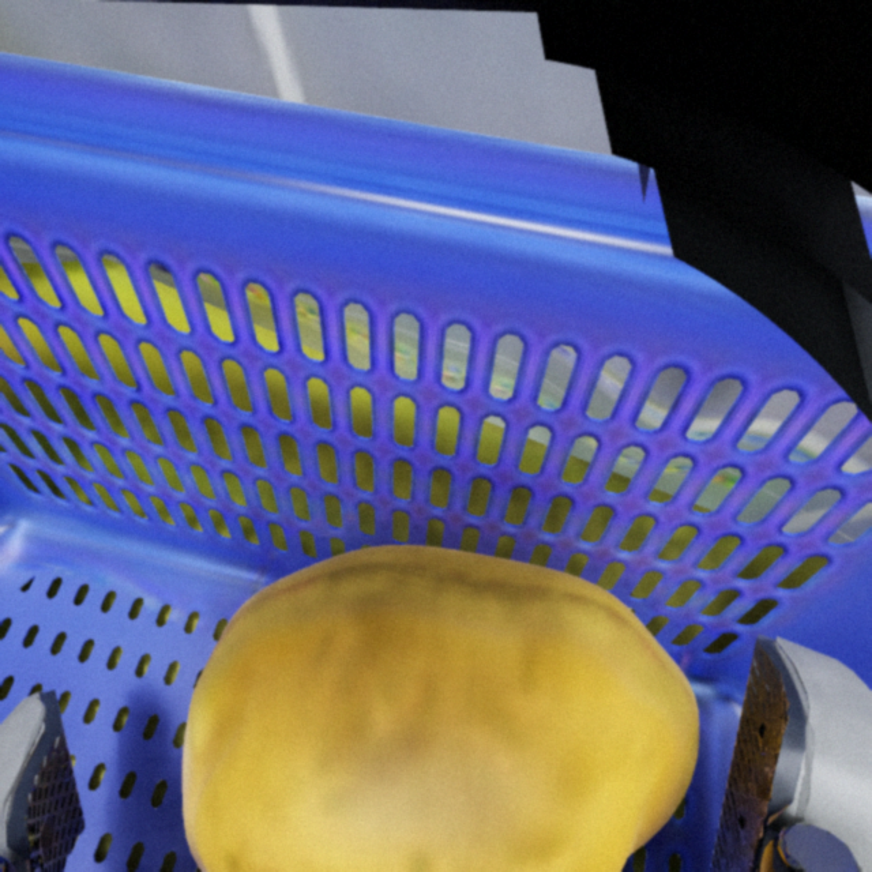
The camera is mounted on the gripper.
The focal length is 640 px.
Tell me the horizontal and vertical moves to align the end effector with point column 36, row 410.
7.2 centimetres left and 5.2 centimetres up in the end effector's frame.
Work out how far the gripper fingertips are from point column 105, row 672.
approx 7.3 centimetres
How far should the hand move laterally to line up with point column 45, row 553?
9.3 centimetres left or so.
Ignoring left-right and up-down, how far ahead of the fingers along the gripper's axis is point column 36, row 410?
0.9 centimetres along the approach axis.
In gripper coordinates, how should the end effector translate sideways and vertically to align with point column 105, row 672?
Aligning the claw with point column 105, row 672 in the tool frame takes 7.1 centimetres left and 1.3 centimetres down.
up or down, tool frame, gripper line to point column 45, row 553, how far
0.7 centimetres up.
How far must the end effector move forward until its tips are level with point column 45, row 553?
Roughly 3.2 centimetres ahead of the tips.
